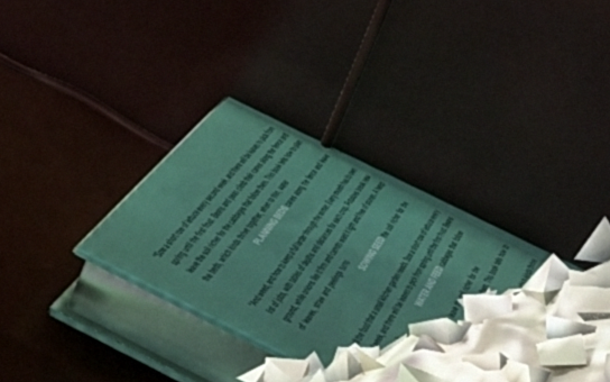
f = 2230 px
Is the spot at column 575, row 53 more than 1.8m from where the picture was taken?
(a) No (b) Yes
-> a
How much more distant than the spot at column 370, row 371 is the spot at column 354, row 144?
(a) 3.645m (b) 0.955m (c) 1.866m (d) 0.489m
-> d
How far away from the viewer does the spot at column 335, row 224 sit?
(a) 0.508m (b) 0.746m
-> b
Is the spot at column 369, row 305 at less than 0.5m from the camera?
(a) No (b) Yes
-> a
